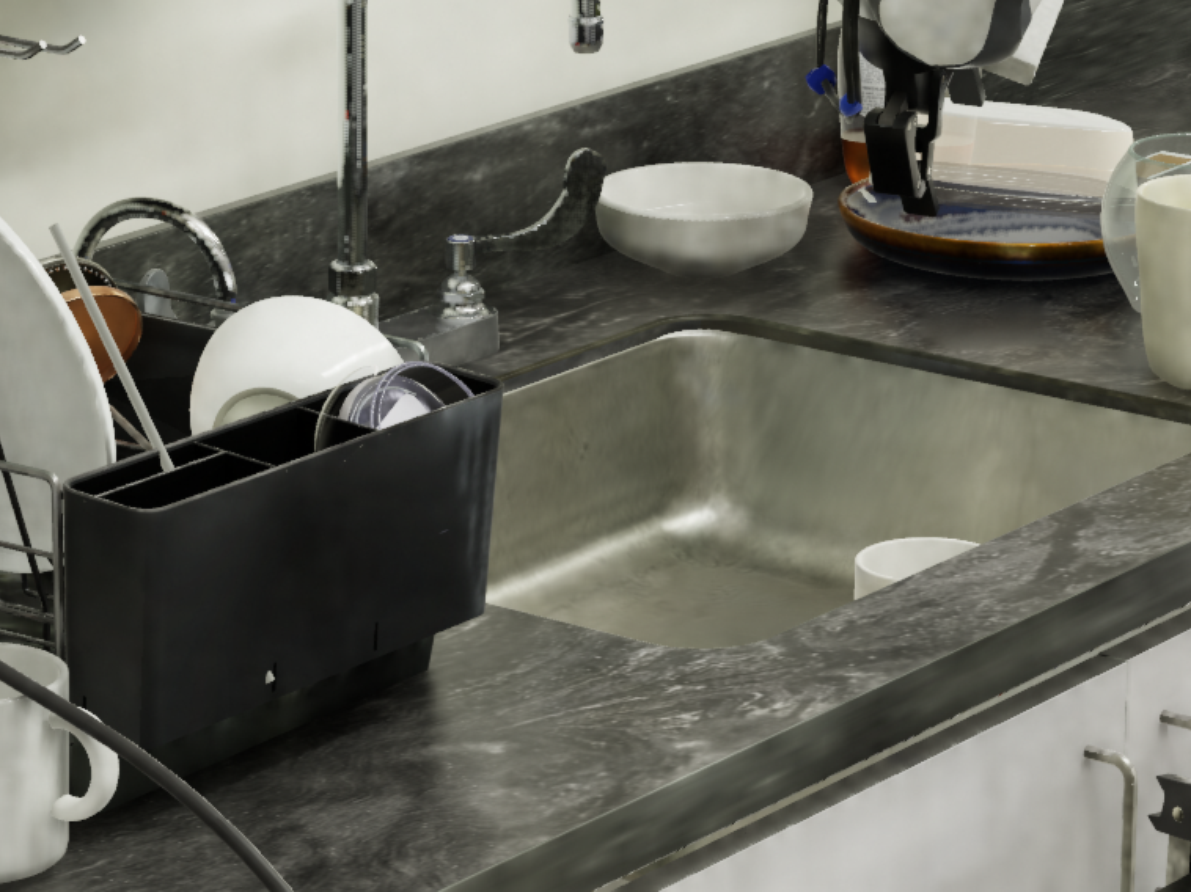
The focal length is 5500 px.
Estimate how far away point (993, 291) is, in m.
3.39
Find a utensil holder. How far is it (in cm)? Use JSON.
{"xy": [179, 646], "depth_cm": 244.9}
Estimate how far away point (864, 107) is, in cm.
362.1
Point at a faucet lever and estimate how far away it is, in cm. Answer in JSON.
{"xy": [586, 197], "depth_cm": 328.6}
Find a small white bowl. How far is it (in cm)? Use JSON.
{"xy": [652, 212], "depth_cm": 336.8}
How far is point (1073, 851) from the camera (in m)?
2.87
